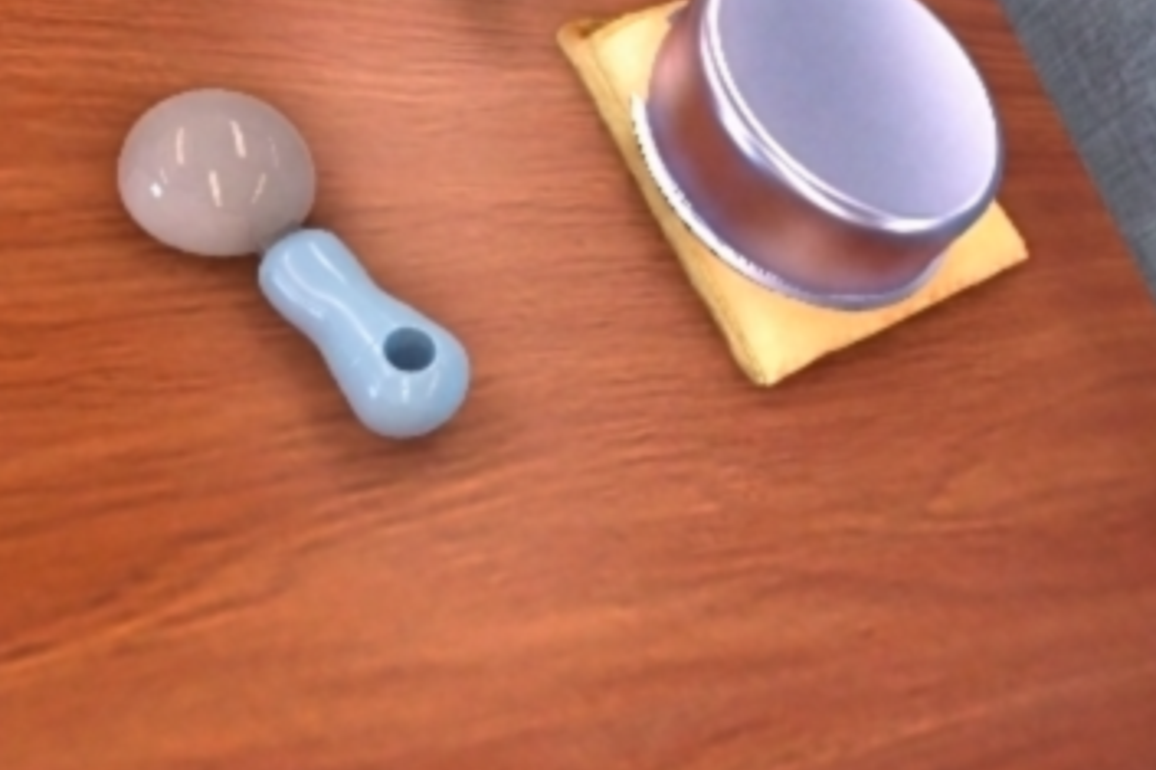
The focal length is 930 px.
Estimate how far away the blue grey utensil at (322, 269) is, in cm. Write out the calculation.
True span: about 7.8 cm
Endpoints: (147, 112), (464, 396)
Span in pixels = sqrt((464 - 147)^2 + (396 - 112)^2) = 426 px
Distance from the camera = focal length * true span / span in pixels = 930 * 7.8 / 426 = 17.0 cm
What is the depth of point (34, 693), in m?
0.141
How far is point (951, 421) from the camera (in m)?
0.232
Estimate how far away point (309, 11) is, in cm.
21.6
